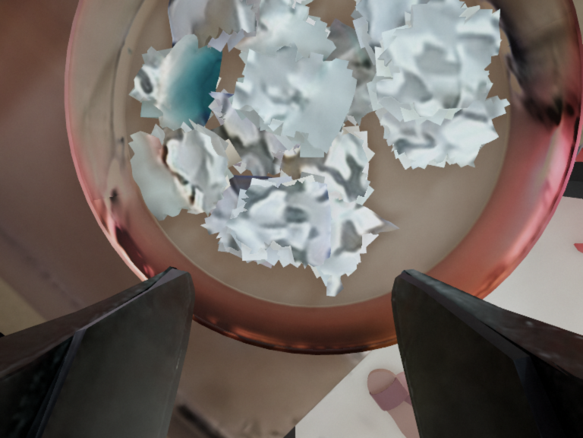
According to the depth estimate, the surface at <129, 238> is 252 mm from the camera.
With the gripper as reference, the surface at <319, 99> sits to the right.
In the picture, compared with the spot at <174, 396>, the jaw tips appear higher.
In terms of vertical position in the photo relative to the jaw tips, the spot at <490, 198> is further up.
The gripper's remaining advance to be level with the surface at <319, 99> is 164 mm.
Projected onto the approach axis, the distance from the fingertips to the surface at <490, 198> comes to 156 mm.
